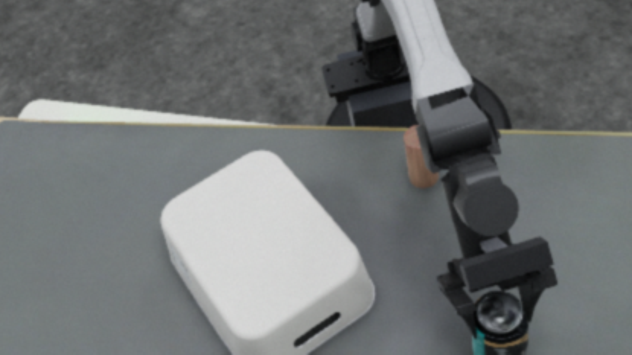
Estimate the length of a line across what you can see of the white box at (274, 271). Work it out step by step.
Physical span ≈ 28.9 cm
Edge pixels: (210, 175), (322, 344)
Span in the image = √((322 − 210)² + (344 − 175)²) = 203 px
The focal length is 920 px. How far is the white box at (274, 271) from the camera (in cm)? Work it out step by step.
Depth = focal length × physical span ÷ span in the image = 920 × 28.9 ÷ 203 = 131.0 cm
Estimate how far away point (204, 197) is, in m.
1.293
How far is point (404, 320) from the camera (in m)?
1.216
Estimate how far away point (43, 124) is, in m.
1.578
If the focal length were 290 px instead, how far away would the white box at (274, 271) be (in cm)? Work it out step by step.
Depth = focal length × physical span ÷ span in the image = 290 × 28.9 ÷ 203 = 41.3 cm
